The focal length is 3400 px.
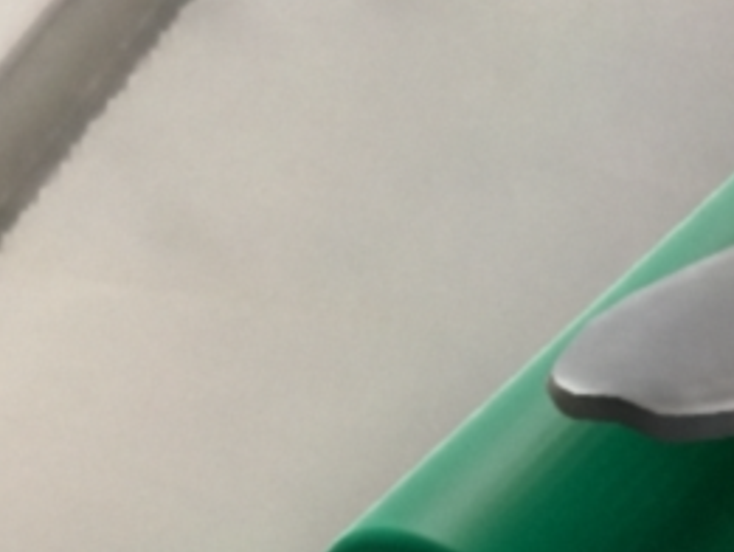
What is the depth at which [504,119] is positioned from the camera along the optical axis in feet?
1.012

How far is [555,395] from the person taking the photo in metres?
0.214

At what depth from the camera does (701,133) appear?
0.306 meters

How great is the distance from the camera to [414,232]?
297 millimetres

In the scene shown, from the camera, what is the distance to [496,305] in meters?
0.290

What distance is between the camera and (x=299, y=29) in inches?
12.59

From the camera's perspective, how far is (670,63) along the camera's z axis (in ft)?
1.030

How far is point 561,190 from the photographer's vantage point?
11.84 inches
